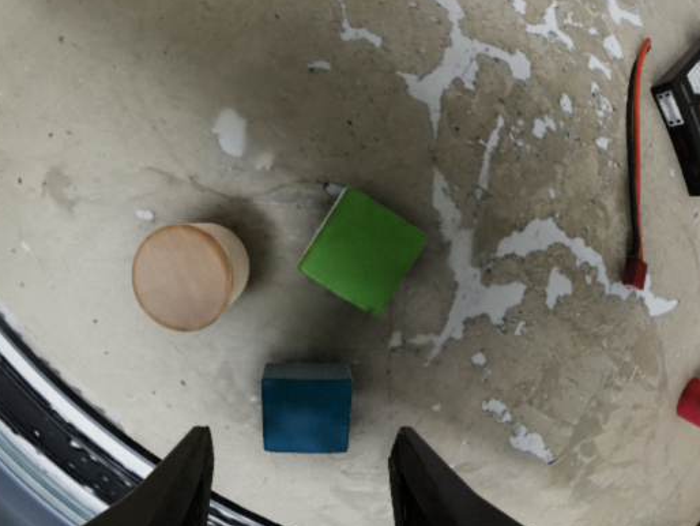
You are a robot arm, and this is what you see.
**Project the fingertip-to-blue block at pixel column 289, row 399 vector onto the approach axis: how long is it?**
In the gripper's forward direction, the gap from the tips to the blue block at pixel column 289, row 399 measures 20 mm.

**Report the distance the natural wood round block at pixel column 198, row 267 lies ahead of the fingertips along the gripper's heading.**
The along-axis distance from the fingertips to the natural wood round block at pixel column 198, row 267 works out to 19 mm.

**Distance, please: fingertips to the green block at pixel column 358, row 243.**
Distance from the fingertips to the green block at pixel column 358, row 243: 61 mm.

**the 3d offset from hand to the black rectangular case at pixel column 688, row 86 in hand frame**
In the end effector's own frame, reaching the black rectangular case at pixel column 688, row 86 takes a move of 204 mm to the right, 123 mm up and 57 mm forward.

